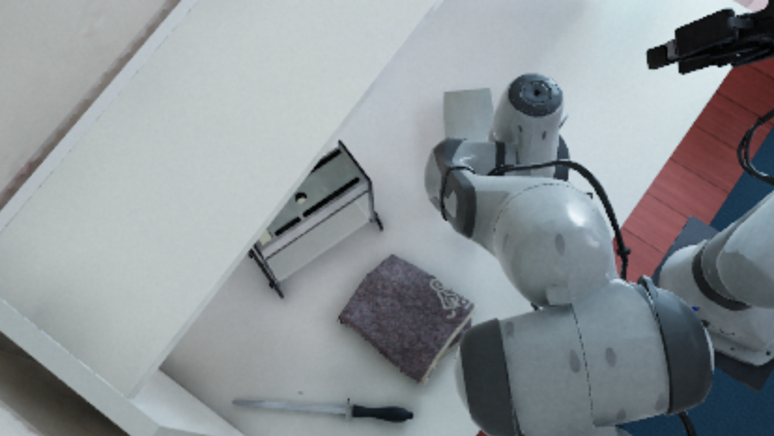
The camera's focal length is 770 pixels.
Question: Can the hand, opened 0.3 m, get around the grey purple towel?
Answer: Yes

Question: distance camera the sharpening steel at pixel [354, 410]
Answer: 1.26 m

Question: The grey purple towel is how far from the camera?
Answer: 1.28 m

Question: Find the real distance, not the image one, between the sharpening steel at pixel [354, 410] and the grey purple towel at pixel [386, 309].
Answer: 0.17 m

